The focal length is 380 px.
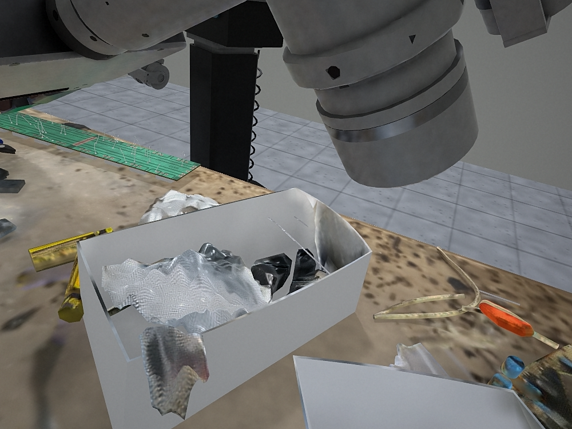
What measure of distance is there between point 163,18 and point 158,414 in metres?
0.193

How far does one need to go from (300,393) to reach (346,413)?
1.58 inches

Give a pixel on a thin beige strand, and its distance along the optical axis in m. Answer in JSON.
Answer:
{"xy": [391, 308], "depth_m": 0.299}

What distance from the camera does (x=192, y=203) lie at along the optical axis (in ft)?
1.231

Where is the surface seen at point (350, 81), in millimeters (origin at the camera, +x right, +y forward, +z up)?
(24, 139, 48)

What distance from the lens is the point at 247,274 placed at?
26.5cm

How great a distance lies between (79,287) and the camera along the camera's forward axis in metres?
0.261

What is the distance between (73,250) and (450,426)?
277 mm

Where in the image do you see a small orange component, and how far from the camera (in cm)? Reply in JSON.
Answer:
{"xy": [507, 321], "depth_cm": 26.7}

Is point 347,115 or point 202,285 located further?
point 202,285

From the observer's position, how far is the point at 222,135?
42.35 inches

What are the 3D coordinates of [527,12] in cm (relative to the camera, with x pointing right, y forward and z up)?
(21.9, 34.5, 18.3)

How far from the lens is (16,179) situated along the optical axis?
38.7 centimetres

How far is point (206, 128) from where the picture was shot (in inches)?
42.04

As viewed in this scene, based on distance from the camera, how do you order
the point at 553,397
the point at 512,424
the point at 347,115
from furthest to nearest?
the point at 553,397 → the point at 512,424 → the point at 347,115

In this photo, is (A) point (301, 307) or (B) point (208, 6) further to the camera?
(A) point (301, 307)

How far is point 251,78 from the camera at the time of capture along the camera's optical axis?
1.046m

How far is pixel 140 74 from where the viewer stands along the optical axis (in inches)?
49.76

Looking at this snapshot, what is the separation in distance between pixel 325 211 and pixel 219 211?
0.284ft

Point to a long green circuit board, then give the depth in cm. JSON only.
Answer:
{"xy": [59, 135], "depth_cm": 48.0}
